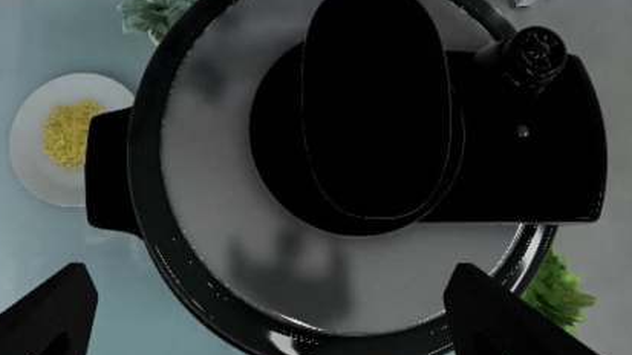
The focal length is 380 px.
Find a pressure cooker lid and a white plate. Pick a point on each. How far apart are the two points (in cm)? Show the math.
Pressure cooker lid: at (271, 198), depth ≈ 18.9 cm
White plate: at (87, 87), depth ≈ 44.1 cm
Offset in the image plane ≈ 24.2 cm
Depth offset = 44.1 - 18.9 = 25.2 cm
Straight-line distance = sqrt(offset in the image plane^2 + depth offset^2) = sqrt(24.2^2 + 25.2^2) = 34.9 cm
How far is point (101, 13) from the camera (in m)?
0.47
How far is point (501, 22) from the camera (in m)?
0.21
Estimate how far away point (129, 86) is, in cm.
45.3
